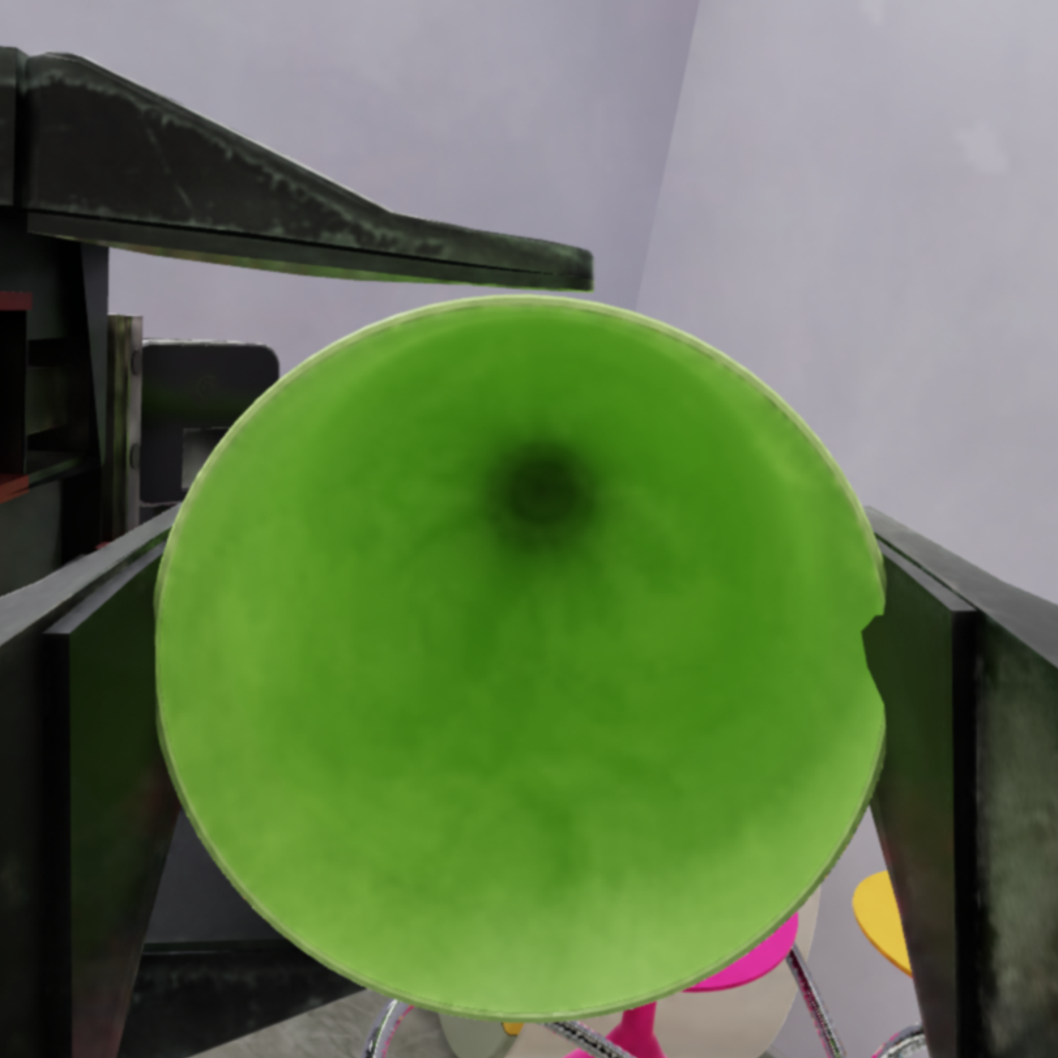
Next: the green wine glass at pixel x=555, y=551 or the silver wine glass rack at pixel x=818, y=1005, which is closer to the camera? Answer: the green wine glass
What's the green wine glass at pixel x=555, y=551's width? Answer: approximately 0.085 m
